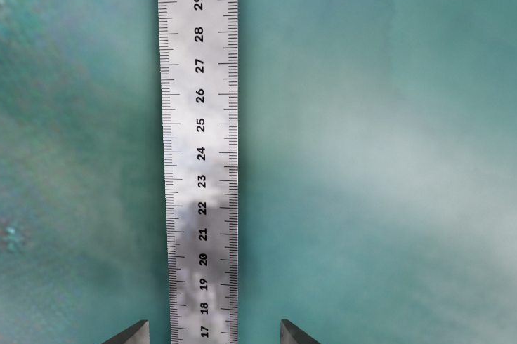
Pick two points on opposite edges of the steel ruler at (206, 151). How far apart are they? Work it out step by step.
Physical size ≈ 2.7 cm
Endpoints: (163, 151), (237, 151)
Size in pixels = 237 − 163 = 74 px
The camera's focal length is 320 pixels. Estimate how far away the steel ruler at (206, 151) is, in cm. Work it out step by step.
Depth = focal length × physical size ÷ size in pixels = 320 × 2.7 ÷ 74 = 11.7 cm
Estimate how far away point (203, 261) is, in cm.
11.8
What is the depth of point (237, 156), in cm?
11.0
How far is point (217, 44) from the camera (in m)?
0.105
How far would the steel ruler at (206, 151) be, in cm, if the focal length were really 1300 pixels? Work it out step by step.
Depth = focal length × physical size ÷ size in pixels = 1300 × 2.7 ÷ 74 = 47.4 cm
